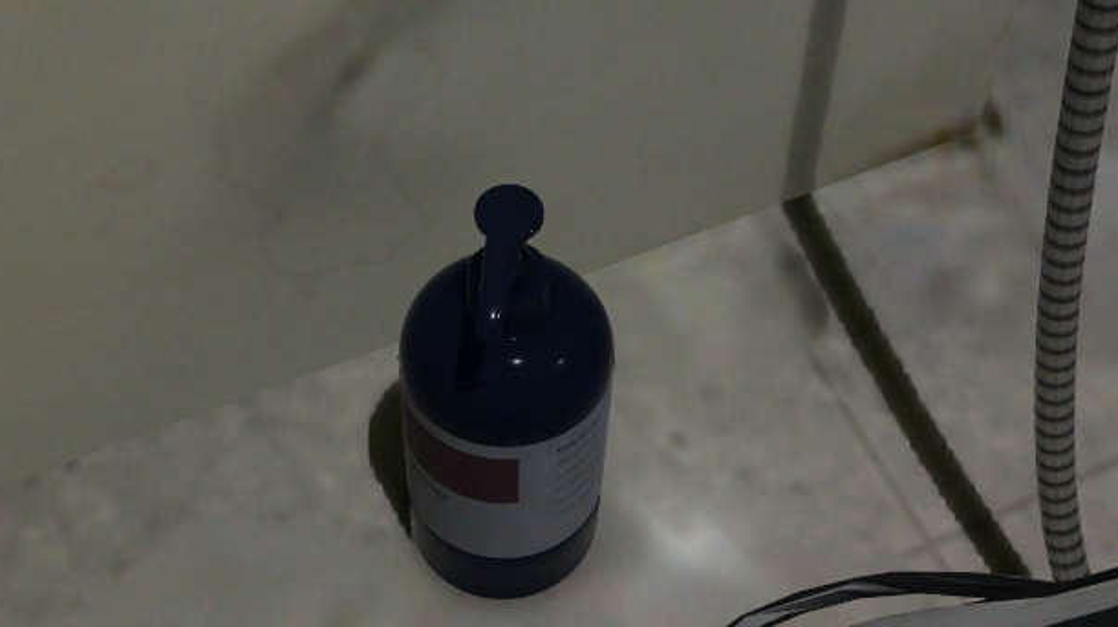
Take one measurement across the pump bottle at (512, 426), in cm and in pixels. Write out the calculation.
Physical span ≈ 6.9 cm
Opposite edges: (402, 423), (607, 429)
Apparent span = √((607 − 402)² + (429 − 423)²) = 205 px
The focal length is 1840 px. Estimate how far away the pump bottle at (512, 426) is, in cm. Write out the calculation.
Depth = focal length × physical span / apparent span = 1840 × 6.9 / 205 = 61.9 cm
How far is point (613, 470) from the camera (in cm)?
72.7
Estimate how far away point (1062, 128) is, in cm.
54.1
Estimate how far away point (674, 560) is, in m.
0.706
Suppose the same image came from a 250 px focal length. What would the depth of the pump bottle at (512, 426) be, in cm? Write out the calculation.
Depth = focal length × physical span / apparent span = 250 × 6.9 / 205 = 8.4 cm
